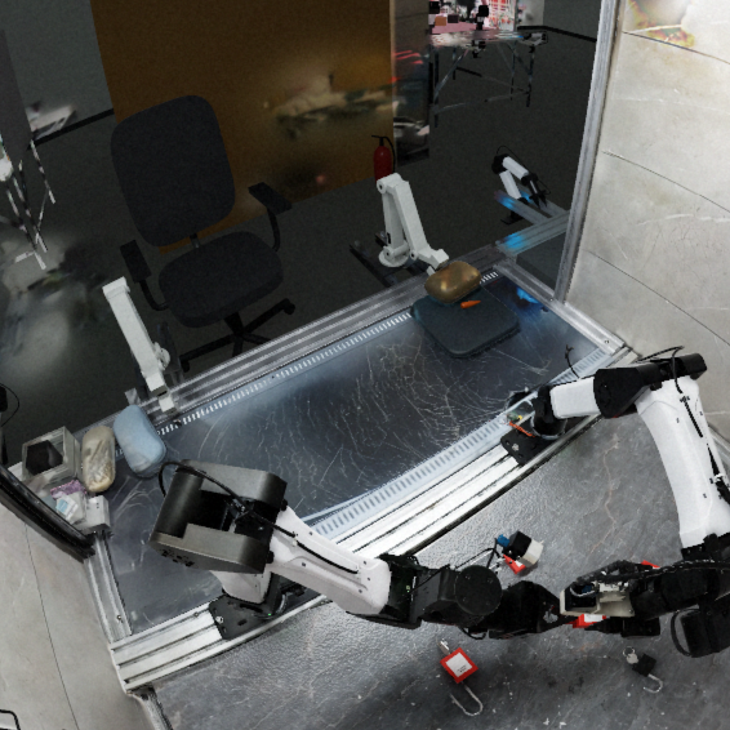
Q: The spot at pixel (44, 646) and the beige case at (103, 450): how much farther off is the second one? A rough figure will do.
A: 40 cm
Q: Would the spot at pixel (243, 710) be more than 100 cm from the camera in this shot?
A: no
Q: How far is the dark rounded square slab at (468, 333) from where the picture was taken? A rough figure will do.
A: 105 cm
Q: how about the pale blue case at (147, 452), is it farther than 40 cm from the camera
A: yes
Q: I'm trying to figure out if the spot at pixel (498, 719) or the spot at pixel (395, 383) is closer to the camera. Which?
A: the spot at pixel (498, 719)
Q: In this picture, how far from the camera is the spot at pixel (392, 286)? A rough figure will do.
A: 122 cm
Q: i need the depth for the spot at pixel (471, 352)
A rough figure will do.
A: 102 cm
